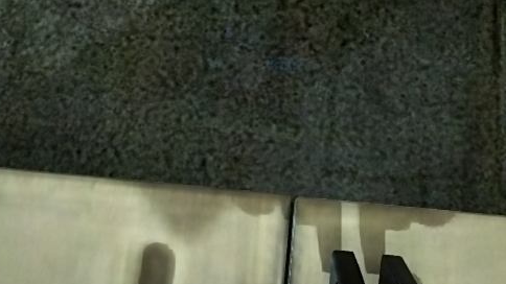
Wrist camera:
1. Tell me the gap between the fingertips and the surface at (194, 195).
About 6.9 centimetres
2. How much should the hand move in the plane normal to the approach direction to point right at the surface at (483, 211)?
Right by 16.3 centimetres and down by 7.3 centimetres
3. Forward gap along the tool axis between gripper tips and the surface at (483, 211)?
About 31.1 centimetres
